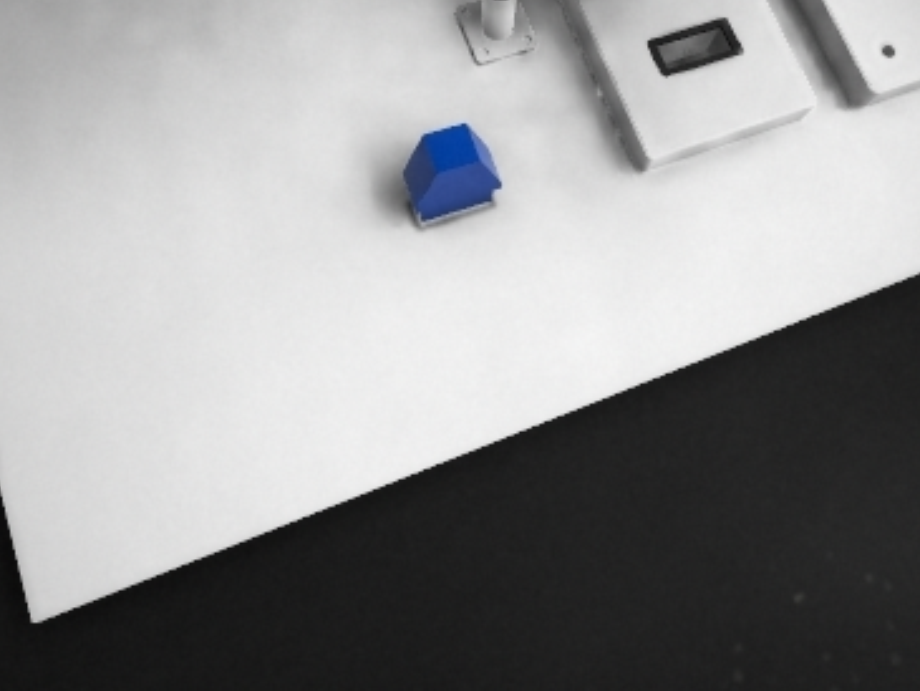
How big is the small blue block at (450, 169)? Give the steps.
Physical size ≈ 2.0 cm
Edge pixels: (406, 184), (490, 156)
Size in pixels = √((490 − 406)² + (184 − 156)²) = 89 px
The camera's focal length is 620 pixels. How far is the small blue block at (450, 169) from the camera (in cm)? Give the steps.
Depth = focal length × physical size ÷ size in pixels = 620 × 2.0 ÷ 89 = 13.9 cm
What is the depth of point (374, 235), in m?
0.149
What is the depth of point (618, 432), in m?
0.152
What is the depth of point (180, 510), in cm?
13.2
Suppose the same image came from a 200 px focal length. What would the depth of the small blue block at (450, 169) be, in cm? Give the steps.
Depth = focal length × physical size ÷ size in pixels = 200 × 2.0 ÷ 89 = 4.5 cm
